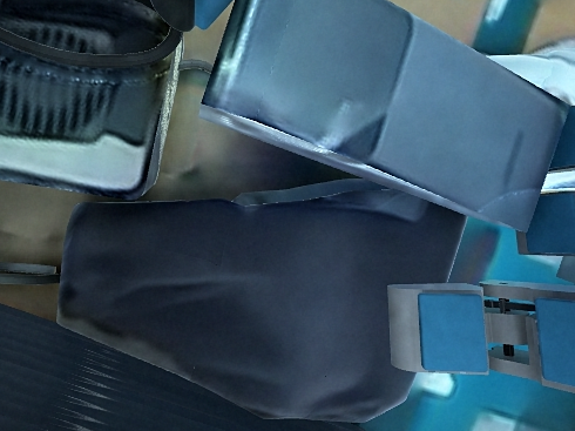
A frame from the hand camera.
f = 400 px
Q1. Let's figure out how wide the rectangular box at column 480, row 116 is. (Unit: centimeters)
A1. 5.9cm

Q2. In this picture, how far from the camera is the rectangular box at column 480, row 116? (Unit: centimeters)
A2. 13.7cm

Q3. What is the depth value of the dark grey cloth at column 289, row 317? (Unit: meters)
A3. 0.159m

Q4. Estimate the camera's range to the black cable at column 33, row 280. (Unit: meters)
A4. 0.174m

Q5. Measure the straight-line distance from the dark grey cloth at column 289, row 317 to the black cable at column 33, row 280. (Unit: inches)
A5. 4.5in

